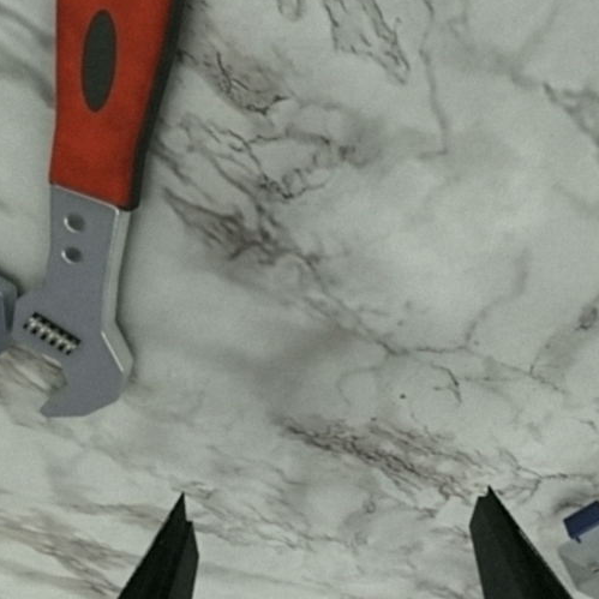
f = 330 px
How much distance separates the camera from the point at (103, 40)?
3.6 inches
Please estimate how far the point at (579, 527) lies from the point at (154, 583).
10.4 inches
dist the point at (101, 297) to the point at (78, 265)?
0.6 inches
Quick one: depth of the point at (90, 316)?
6.0 inches
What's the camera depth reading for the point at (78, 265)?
5.5 inches
